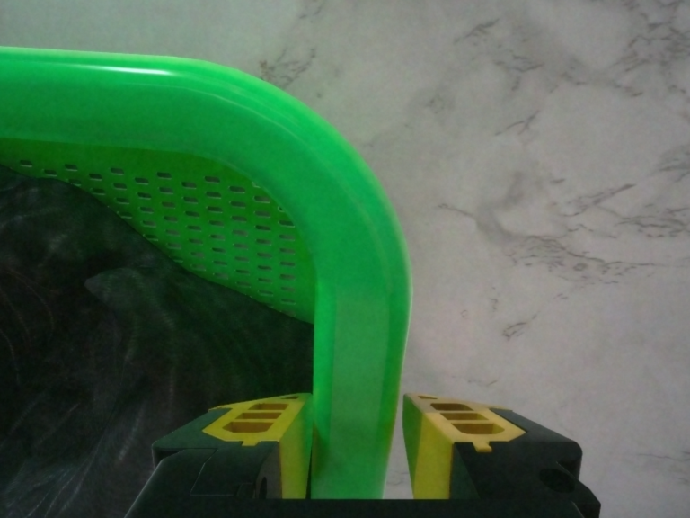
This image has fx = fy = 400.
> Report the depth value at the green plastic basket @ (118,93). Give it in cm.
Approximately 8.1 cm
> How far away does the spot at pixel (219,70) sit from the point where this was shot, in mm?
Approximately 82 mm
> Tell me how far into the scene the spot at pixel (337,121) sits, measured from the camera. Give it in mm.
Approximately 177 mm
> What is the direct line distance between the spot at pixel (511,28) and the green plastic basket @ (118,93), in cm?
Approximately 14.2 cm
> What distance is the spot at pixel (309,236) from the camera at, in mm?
Approximately 90 mm
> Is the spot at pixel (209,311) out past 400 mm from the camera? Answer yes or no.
No
